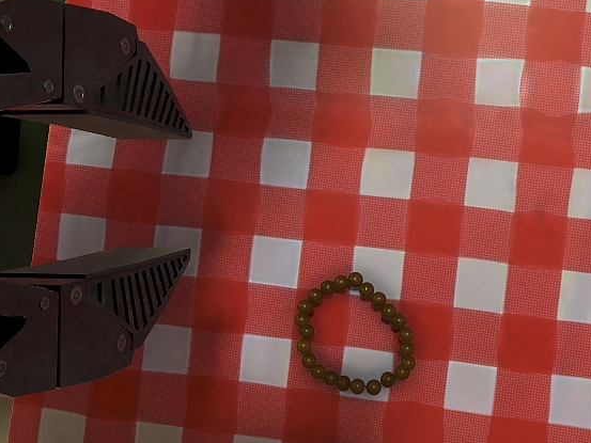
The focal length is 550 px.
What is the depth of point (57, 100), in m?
0.130
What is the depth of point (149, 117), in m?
0.171
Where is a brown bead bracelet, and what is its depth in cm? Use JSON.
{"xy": [404, 333], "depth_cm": 27.2}
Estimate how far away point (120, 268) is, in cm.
15.5
